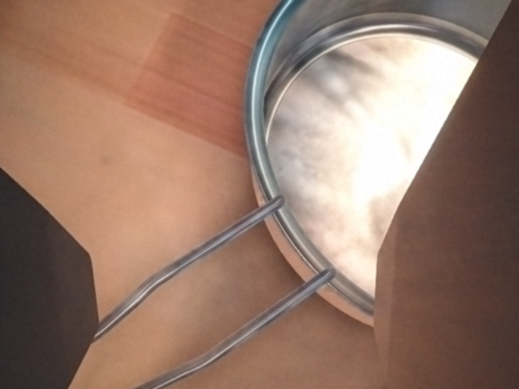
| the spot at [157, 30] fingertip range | 10.1 cm |
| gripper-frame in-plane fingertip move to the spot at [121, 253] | left: 3.1 cm, then down: 2.1 cm |
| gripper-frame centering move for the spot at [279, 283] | right: 0.5 cm, then down: 3.0 cm |
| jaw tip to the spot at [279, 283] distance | 6.6 cm |
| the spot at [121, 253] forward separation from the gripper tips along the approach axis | 5.6 cm |
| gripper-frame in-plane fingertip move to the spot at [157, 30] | left: 2.7 cm, then up: 2.5 cm |
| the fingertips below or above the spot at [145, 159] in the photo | below |
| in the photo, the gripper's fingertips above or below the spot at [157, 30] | below |
